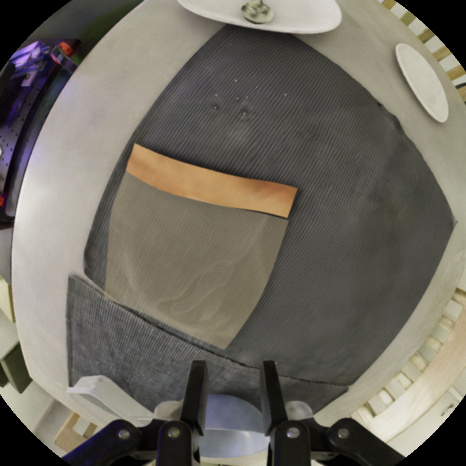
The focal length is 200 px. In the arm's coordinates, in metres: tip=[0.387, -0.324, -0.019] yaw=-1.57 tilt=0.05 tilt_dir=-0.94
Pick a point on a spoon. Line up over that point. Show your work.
Spoon: at (261, 16)
Where the gripper would land: (229, 300)
Error right in the image ≈ 0.031 m
Error up in the image ≈ 0.282 m
Image right, in the arm's axes = (cos(yaw), sin(yaw)) = (cos(-1.57), sin(-1.57)) = (0.001, -1.000)
Image up, in the arm's axes = (-sin(yaw), cos(yaw)) = (1.000, 0.001)
Move = error right * image right + error up * image up = 0.031 * (0.001, -1.000) + 0.282 * (1.000, 0.001) = (0.282, -0.031) m
Target = tip + move = (0.387, -0.324) + (0.282, -0.031) = (0.669, -0.355) m
Distance to move = sqrt(0.282^2 + (-0.031)^2) = 0.284 m
Lined up already (within 0.02 m)? 0.284 >= 0.02, so no
